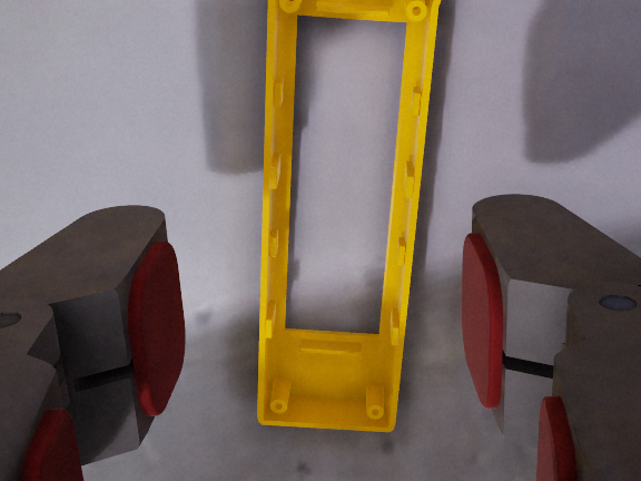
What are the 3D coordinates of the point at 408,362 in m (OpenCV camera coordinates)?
(0.027, 0.036, 0.276)

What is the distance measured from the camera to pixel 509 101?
9.68 inches

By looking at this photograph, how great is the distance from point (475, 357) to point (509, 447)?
111mm

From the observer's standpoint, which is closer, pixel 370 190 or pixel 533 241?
pixel 533 241

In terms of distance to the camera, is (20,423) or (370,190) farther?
(370,190)

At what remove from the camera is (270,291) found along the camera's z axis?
0.854ft

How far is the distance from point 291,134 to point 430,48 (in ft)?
0.150

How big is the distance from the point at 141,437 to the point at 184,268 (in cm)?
9.2

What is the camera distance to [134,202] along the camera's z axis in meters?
0.261

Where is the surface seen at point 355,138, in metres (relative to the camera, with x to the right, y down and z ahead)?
(0.010, -0.028, 0.251)

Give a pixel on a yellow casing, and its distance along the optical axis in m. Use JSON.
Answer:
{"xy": [294, 370], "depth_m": 0.275}

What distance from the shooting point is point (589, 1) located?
0.235 m

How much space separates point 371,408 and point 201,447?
60mm

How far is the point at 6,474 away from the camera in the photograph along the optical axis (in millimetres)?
117

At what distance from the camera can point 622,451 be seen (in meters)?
0.112

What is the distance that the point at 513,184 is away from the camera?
0.254 metres

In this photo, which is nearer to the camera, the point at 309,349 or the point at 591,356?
the point at 591,356

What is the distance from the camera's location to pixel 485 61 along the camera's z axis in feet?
0.794
